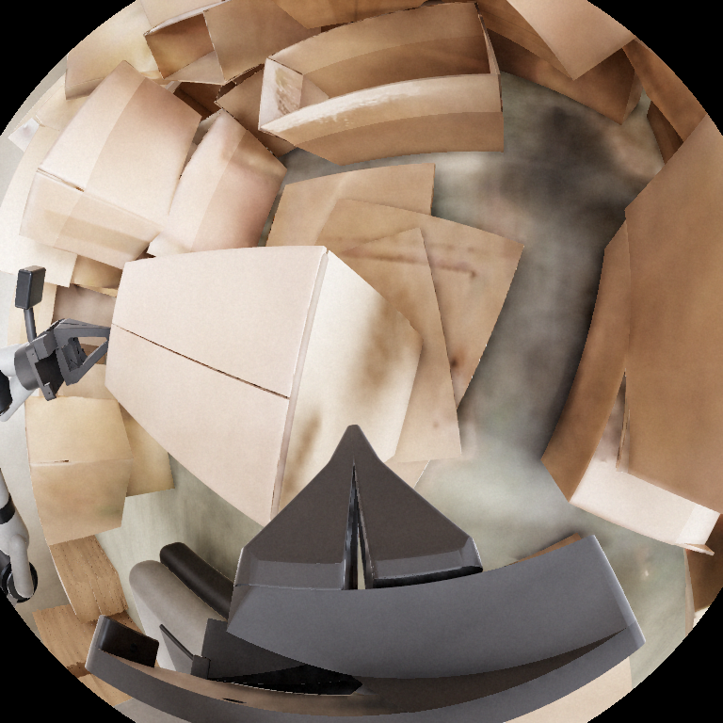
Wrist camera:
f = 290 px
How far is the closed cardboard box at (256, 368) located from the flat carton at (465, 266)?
0.25 m
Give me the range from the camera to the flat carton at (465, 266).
0.29 m
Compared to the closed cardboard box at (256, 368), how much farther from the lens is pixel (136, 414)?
0.06 m
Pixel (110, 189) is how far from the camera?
0.20 m
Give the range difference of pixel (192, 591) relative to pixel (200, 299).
0.17 m
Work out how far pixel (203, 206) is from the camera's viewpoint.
0.34 m
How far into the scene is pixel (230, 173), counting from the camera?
0.36 m
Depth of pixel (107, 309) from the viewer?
0.67 m
